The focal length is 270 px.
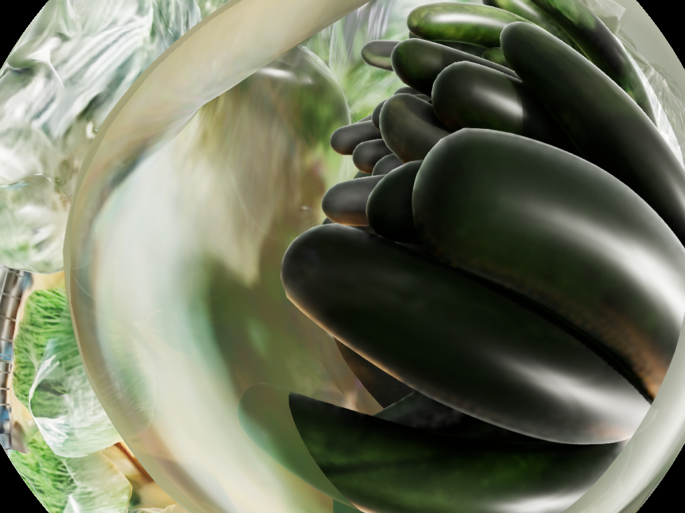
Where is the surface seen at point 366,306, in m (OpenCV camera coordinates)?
(0.006, 0.012, 0.062)

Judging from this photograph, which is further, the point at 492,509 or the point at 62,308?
the point at 62,308

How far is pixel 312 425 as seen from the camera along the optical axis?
8.3 centimetres

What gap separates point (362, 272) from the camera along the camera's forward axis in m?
0.064

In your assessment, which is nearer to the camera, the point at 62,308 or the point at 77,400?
the point at 77,400

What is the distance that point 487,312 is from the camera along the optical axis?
5.6cm

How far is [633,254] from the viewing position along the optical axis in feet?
0.097

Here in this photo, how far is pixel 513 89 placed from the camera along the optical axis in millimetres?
71

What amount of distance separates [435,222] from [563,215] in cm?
2.4

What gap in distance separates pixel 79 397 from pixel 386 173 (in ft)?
2.373

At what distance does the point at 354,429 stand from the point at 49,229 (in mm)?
331

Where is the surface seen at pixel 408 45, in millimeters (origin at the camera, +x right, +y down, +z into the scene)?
(32, -101, 98)

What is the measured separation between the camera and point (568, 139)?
2.84 inches

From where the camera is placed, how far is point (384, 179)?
2.88 inches

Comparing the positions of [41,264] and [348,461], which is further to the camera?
[41,264]

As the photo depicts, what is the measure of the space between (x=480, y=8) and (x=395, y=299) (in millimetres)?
192

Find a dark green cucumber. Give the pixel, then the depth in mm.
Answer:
(479,220), 40 mm

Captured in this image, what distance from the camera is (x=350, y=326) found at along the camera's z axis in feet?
0.213
